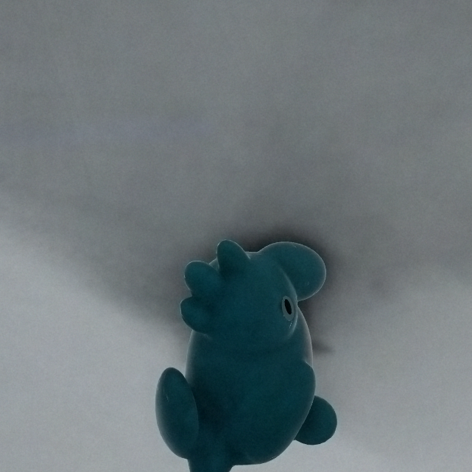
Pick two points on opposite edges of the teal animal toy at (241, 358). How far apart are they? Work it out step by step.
Real span ≈ 7.3 cm
Endpoints: (233, 241), (249, 464)
Span in the image = sqrt((249 - 233)^2 + (464 - 241)^2) = 224 px
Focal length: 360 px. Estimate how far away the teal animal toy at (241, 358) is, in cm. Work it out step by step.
Distance from the camera = focal length * real span / span in the image = 360 * 7.3 / 224 = 11.7 cm
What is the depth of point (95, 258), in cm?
13.8
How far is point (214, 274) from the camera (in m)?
0.106
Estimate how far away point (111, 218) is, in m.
0.133
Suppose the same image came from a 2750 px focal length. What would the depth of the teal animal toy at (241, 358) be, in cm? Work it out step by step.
Distance from the camera = focal length * real span / span in the image = 2750 * 7.3 / 224 = 89.6 cm
